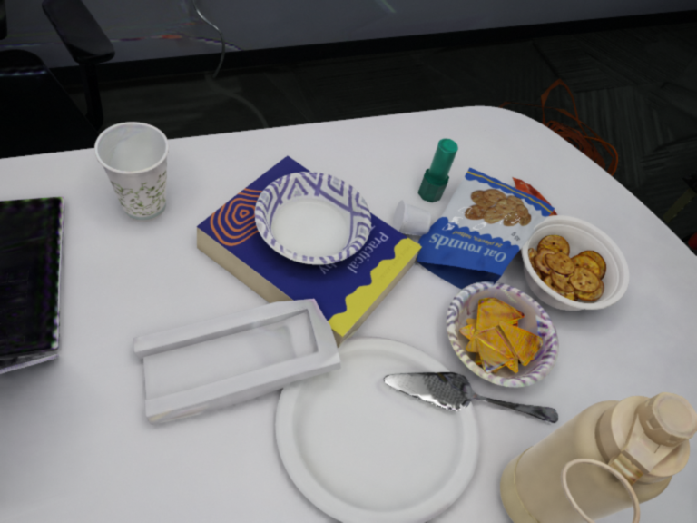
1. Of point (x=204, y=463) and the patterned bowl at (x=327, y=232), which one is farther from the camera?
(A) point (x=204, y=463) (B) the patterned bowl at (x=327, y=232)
(B) the patterned bowl at (x=327, y=232)
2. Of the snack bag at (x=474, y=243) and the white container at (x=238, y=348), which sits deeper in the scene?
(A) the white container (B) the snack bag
(B) the snack bag
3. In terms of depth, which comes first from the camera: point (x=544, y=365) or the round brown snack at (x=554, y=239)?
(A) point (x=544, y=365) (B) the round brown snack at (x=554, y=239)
(A) point (x=544, y=365)
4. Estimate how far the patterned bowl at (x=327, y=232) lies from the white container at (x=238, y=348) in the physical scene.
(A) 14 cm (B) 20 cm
(B) 20 cm
